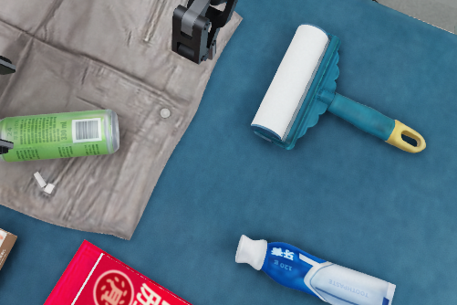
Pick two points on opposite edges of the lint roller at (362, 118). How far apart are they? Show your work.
Actual size ≈ 21.3 cm
Edge pixels: (275, 75), (424, 148)
Size in the image = sqrt((424 - 275)^2 + (148 - 75)^2) = 166 px
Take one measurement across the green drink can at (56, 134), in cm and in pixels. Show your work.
Actual size ≈ 5.6 cm
Edge pixels: (55, 113), (58, 157)
Size in the image = sqrt((58 - 55)^2 + (157 - 113)^2) = 44 px
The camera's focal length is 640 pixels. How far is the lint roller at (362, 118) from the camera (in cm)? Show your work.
Distance = focal length * actual size / size in the image = 640 * 21.3 / 166 = 82.1 cm
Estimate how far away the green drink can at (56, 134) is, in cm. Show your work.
Distance = focal length * actual size / size in the image = 640 * 5.6 / 44 = 81.5 cm
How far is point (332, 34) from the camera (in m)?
0.899
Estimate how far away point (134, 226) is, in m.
0.806
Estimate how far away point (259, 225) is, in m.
0.810
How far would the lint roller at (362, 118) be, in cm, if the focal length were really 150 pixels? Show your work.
Distance = focal length * actual size / size in the image = 150 * 21.3 / 166 = 19.2 cm
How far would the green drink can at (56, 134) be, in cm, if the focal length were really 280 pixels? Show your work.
Distance = focal length * actual size / size in the image = 280 * 5.6 / 44 = 35.6 cm
